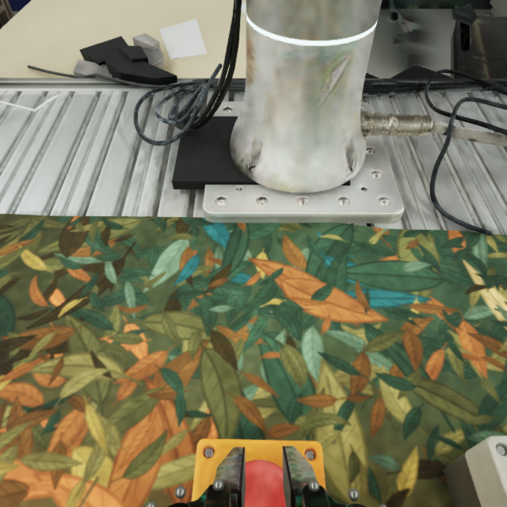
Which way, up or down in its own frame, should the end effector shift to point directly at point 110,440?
down
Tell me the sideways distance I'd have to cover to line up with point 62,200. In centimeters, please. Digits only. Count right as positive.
-22
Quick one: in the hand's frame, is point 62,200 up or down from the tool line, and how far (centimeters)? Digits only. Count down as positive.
-15
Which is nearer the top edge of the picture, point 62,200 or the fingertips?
point 62,200
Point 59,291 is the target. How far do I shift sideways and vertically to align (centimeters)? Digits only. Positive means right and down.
-19, -6
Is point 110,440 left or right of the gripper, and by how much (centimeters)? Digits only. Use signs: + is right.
-11
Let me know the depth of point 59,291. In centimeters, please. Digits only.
40
